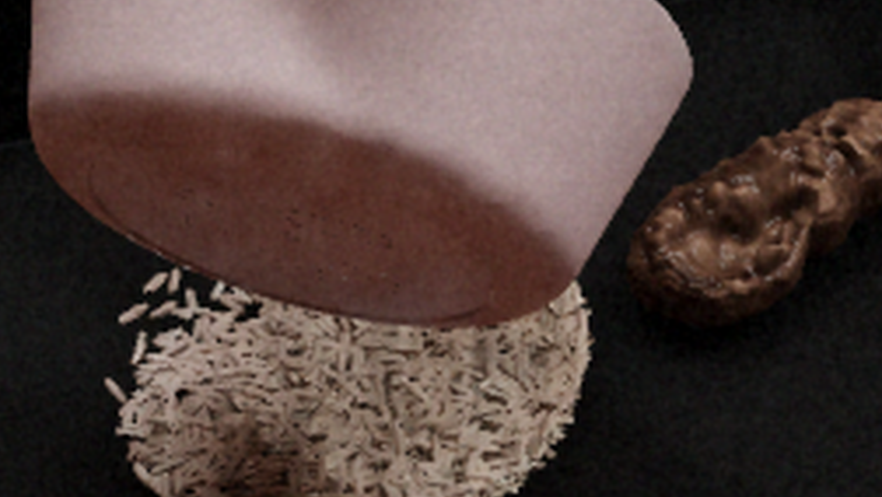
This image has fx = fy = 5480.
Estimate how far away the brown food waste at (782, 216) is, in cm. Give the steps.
Real size ≈ 2.5 cm
Edge pixels: (745, 153), (807, 258)
Apparent size = √((807 − 745)² + (258 − 153)²) = 122 px
Depth = focal length × real size / apparent size = 5480 × 2.5 / 122 = 112.3 cm
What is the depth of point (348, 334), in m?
1.07
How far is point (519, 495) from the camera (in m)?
1.06
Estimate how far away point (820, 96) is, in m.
1.13
